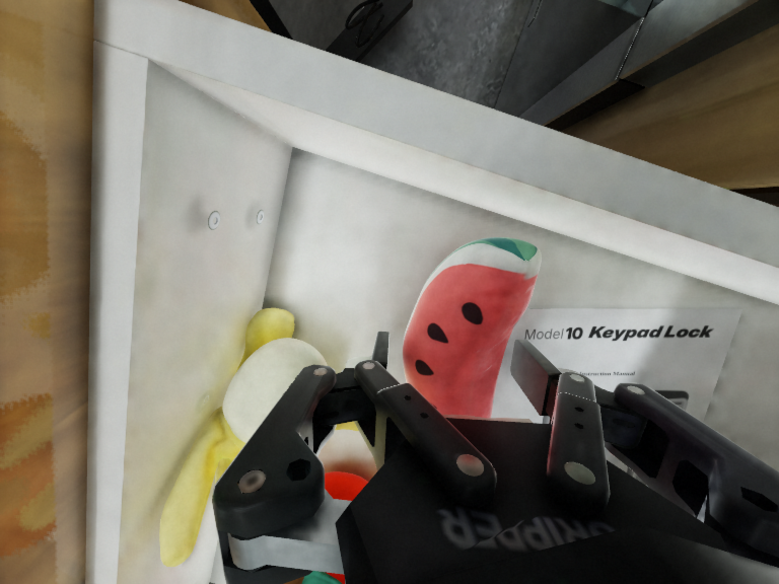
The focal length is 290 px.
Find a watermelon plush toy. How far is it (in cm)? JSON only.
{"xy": [447, 368], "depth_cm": 13.0}
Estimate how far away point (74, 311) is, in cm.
8.0
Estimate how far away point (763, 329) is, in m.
0.172
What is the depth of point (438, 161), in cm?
7.8
